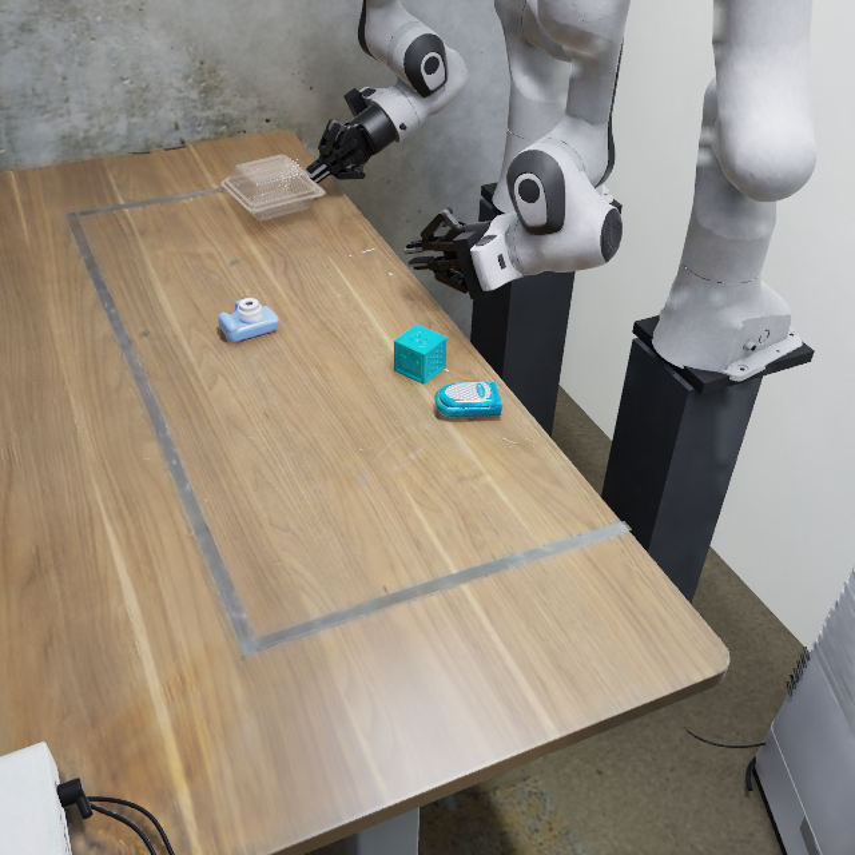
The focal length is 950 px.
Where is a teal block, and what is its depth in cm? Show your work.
Pixel: (418, 345)
Opposite edges: (409, 377), (430, 330)
Size in the image = sqrt((430 - 409)^2 + (377 - 330)^2) = 51 px
Actual size ≈ 7.4 cm
Distance = focal length * actual size / size in the image = 950 * 7.4 / 51 = 137.8 cm
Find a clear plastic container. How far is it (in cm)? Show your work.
Pixel: (263, 181)
Opposite edges: (247, 161), (296, 210)
Size in the image = sqrt((296 - 247)^2 + (210 - 161)^2) = 69 px
Actual size ≈ 12.3 cm
Distance = focal length * actual size / size in the image = 950 * 12.3 / 69 = 169.3 cm
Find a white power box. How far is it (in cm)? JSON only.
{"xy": [27, 832], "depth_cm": 78.9}
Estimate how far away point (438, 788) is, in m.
0.883
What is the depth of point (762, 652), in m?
2.081
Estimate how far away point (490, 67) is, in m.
2.126
